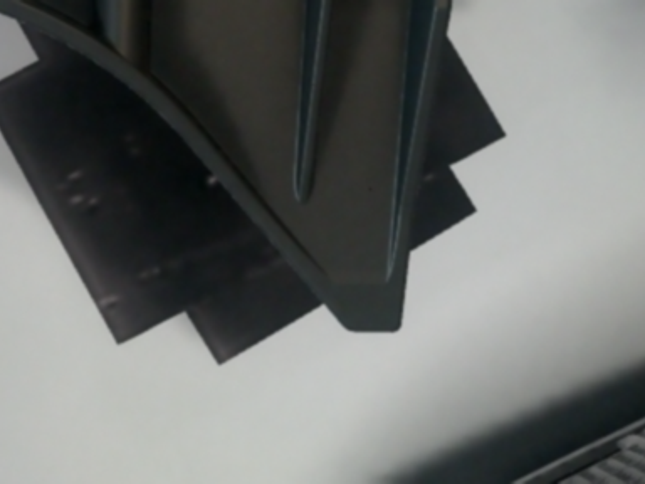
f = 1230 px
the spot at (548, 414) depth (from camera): 15.4 inches
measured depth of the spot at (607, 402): 15.4 inches
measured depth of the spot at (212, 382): 15.7 inches
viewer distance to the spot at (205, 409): 15.6 inches
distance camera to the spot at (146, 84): 9.3 inches
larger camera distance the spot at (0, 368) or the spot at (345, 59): the spot at (0, 368)
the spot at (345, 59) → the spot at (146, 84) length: 1.7 inches
